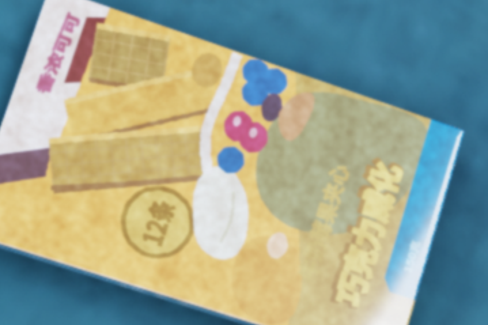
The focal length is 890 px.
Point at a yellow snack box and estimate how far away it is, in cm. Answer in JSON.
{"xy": [83, 125], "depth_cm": 29.5}
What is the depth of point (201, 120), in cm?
30.1
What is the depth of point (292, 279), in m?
0.301
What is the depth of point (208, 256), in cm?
29.8
